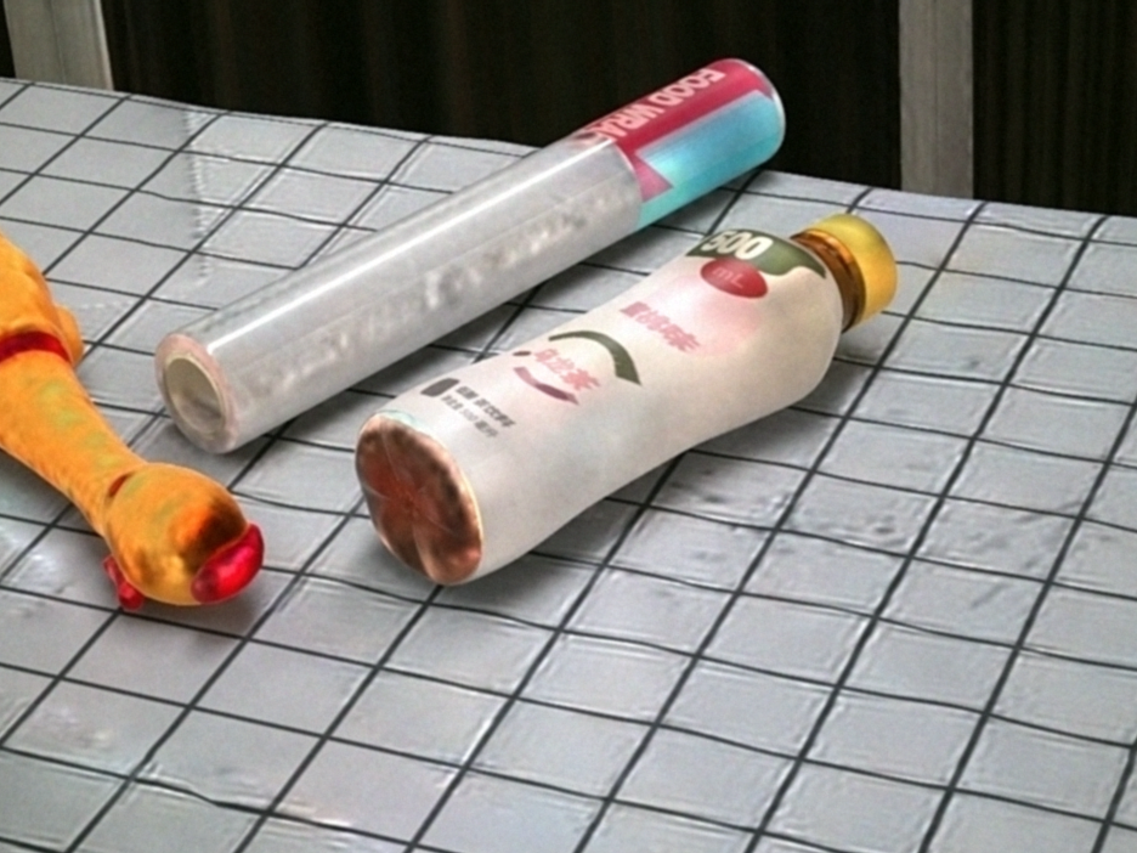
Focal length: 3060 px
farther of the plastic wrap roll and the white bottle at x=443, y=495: The plastic wrap roll
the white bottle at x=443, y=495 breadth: 5.8 cm
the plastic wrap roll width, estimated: 4.6 cm
